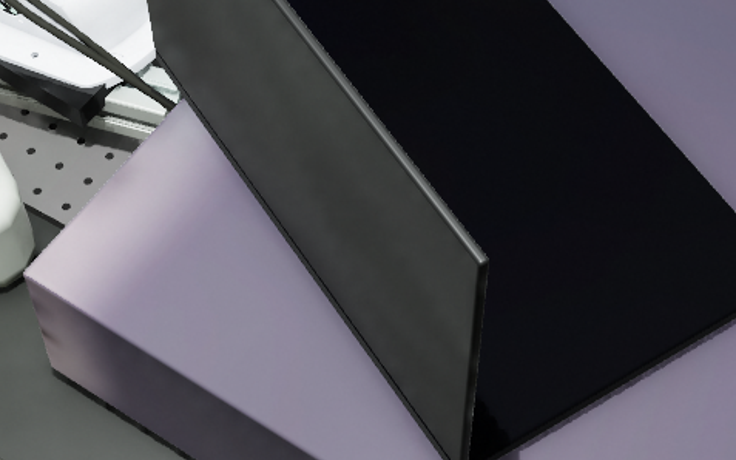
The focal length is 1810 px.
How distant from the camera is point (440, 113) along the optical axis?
44.76 inches

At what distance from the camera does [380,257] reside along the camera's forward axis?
3.105ft

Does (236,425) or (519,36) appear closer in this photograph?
(236,425)

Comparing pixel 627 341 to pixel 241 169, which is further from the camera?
pixel 241 169

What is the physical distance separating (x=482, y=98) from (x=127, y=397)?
0.29m

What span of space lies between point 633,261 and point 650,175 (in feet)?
0.21

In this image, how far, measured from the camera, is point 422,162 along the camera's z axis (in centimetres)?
111.6

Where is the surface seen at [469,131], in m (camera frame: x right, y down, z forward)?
(0.064, -0.061, 1.129)

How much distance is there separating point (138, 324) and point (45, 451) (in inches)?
5.92

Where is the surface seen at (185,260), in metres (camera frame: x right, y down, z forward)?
(-0.110, 0.018, 1.096)

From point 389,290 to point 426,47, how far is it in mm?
256

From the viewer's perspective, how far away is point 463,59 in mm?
1160

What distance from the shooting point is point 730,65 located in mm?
1176

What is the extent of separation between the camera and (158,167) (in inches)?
44.61

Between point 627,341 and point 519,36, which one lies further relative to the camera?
point 519,36

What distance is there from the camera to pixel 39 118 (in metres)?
1.31

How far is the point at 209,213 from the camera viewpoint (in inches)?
43.88

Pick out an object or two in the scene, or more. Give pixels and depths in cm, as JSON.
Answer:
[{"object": "laptop", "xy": [494, 110], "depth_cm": 113.8}, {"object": "purple box", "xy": [239, 331], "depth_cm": 107.0}]
